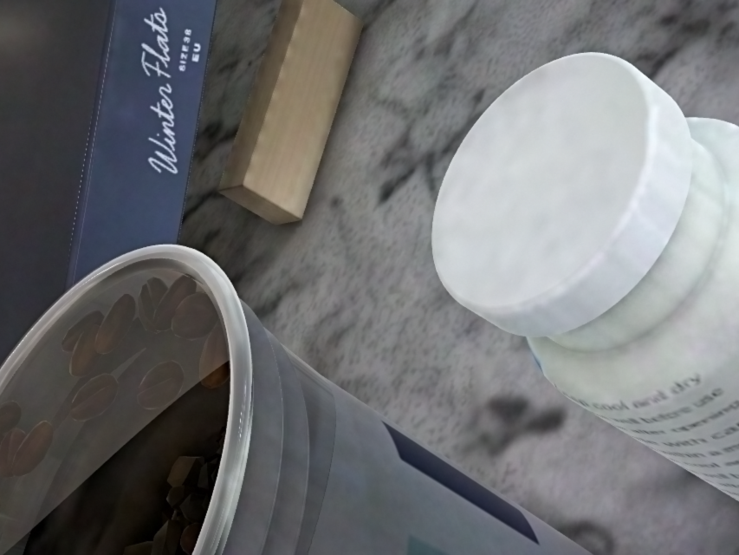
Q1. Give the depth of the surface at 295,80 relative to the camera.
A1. Roughly 0.471 m.

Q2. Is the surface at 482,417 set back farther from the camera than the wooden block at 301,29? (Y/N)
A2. N.

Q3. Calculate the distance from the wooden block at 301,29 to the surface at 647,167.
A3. Roughly 0.275 m.

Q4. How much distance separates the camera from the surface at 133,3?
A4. Roughly 0.410 m.

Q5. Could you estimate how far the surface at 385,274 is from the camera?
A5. Roughly 0.422 m.

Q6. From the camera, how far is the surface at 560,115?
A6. Roughly 0.235 m.

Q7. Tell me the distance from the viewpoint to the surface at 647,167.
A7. Roughly 0.215 m.

